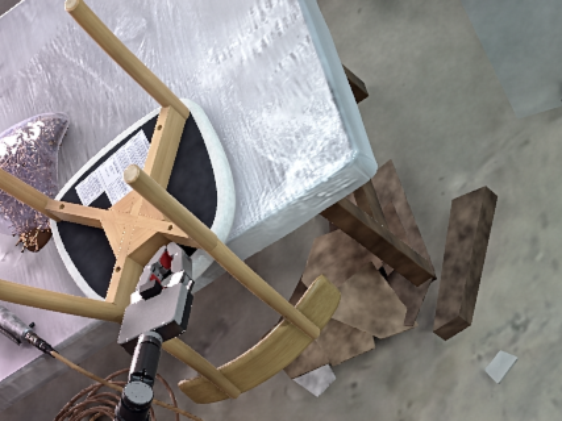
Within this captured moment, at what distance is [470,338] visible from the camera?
4677 mm

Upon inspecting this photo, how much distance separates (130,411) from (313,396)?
42.63 inches

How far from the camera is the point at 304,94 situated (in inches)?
167.26

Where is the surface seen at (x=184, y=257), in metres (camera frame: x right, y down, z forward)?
(-0.194, 0.094, 4.099)

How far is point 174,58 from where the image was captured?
452.2 centimetres

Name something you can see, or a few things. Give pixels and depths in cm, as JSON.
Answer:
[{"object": "light wood chair", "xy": [169, 196], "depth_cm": 389.9}]

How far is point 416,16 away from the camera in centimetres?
518.9

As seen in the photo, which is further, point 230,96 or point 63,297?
point 230,96

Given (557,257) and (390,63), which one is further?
(390,63)

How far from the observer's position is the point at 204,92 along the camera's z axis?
4.421 m

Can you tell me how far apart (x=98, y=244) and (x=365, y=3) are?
130.7cm

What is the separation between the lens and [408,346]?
15.643 ft

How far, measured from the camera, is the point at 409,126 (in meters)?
5.048

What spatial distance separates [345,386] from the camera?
4.825 meters

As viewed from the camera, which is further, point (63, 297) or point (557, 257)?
point (557, 257)

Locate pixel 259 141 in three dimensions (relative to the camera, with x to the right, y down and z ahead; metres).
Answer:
(-0.044, -0.145, 4.265)

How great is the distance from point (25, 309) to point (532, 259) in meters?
1.164

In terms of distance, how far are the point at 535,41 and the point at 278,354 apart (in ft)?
3.643
